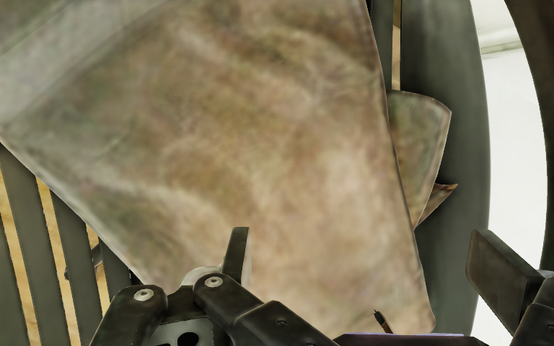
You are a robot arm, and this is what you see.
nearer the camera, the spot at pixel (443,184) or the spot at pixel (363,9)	The spot at pixel (363,9)
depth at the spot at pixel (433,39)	0.297 m
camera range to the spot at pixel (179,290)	0.118 m
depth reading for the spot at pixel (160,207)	0.267 m
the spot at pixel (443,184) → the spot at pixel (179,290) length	0.260 m
